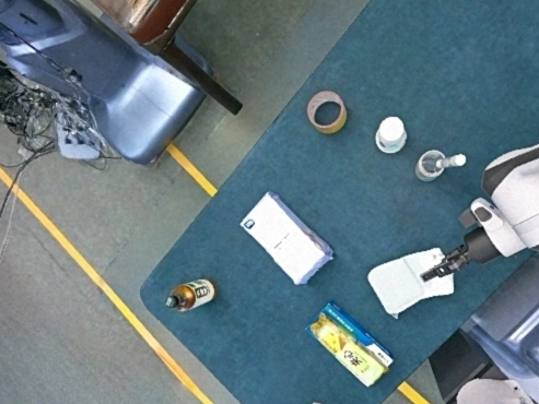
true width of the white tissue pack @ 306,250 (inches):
4.6
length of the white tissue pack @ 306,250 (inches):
8.7
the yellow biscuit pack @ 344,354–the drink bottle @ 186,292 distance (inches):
16.2
